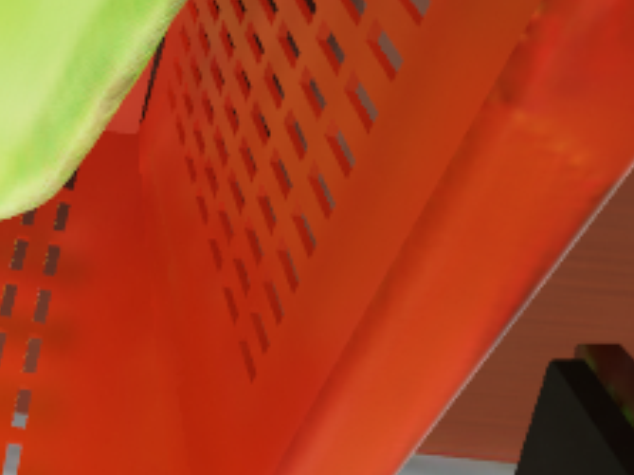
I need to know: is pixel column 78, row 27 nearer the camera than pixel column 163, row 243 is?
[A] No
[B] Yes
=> B
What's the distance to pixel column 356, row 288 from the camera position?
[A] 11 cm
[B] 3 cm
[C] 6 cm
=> A
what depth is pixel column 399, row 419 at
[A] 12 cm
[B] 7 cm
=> A
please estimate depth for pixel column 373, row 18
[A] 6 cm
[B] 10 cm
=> B
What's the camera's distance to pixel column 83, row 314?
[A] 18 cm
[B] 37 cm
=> A
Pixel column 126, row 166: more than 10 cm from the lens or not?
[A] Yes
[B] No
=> A
